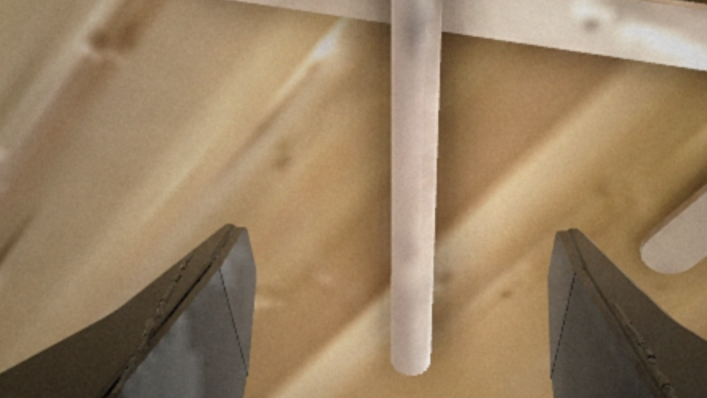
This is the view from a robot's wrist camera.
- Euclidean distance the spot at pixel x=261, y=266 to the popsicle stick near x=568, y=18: 7.4 cm
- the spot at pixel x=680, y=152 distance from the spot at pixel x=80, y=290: 10.9 cm
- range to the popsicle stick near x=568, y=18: 16.5 cm
